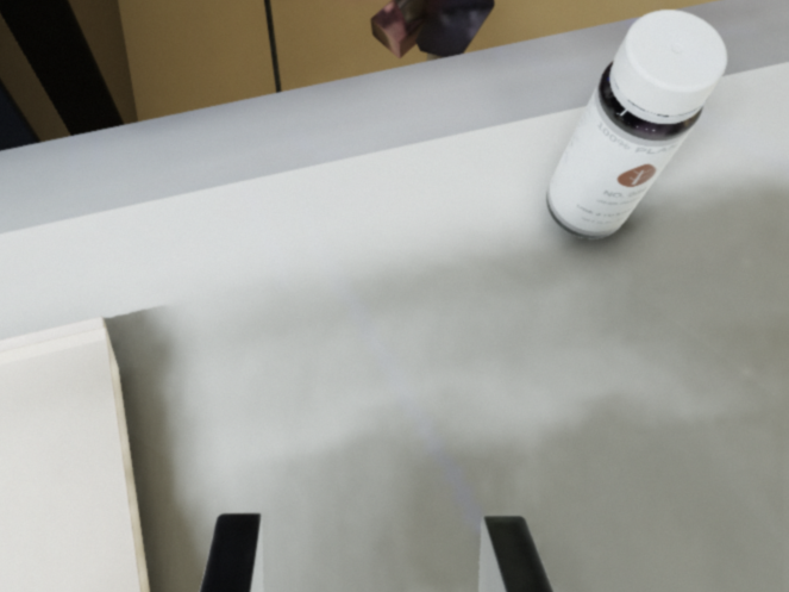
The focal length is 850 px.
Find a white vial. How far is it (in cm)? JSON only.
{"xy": [615, 151], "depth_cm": 20.2}
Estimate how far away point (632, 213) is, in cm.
25.0
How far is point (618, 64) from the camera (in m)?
0.19
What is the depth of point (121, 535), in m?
0.18
